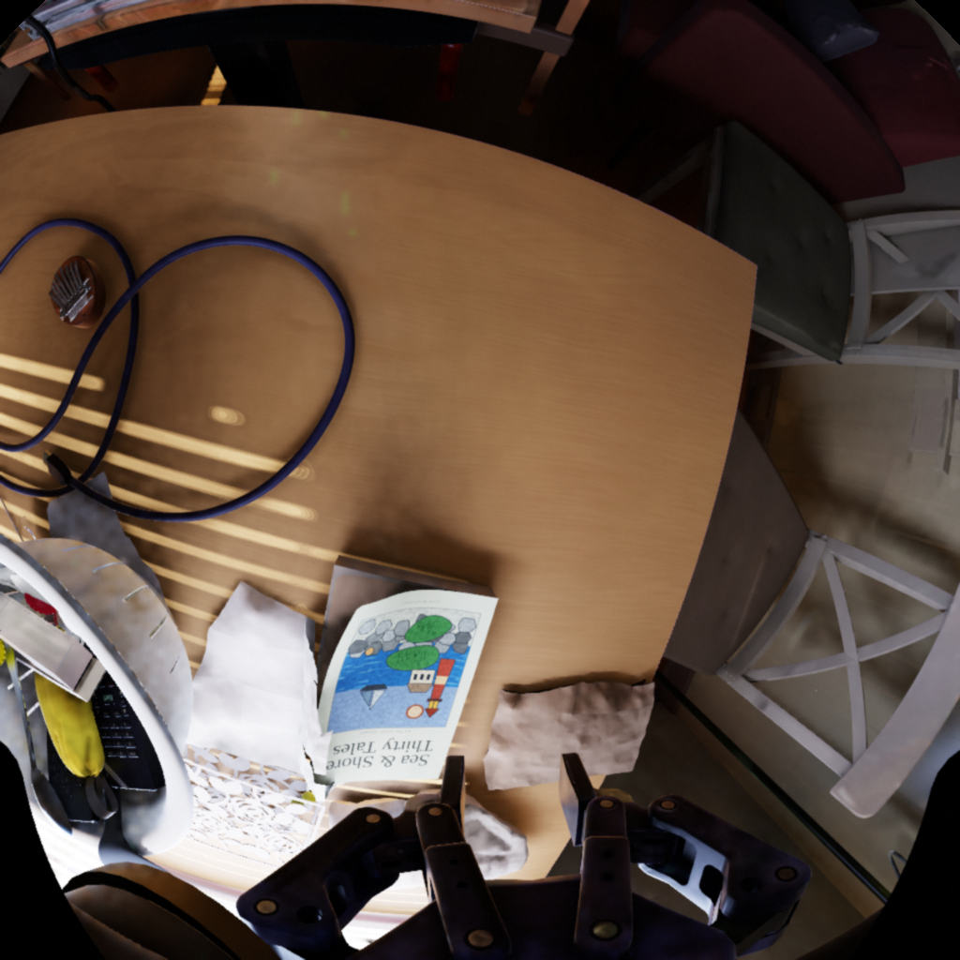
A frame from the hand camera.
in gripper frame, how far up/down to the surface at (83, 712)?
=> down 5 cm
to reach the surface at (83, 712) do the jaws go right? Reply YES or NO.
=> NO
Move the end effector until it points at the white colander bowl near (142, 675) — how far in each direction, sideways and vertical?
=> left 21 cm, then up 1 cm
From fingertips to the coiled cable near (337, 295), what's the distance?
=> 31 cm
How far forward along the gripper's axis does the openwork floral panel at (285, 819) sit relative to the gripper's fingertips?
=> 19 cm
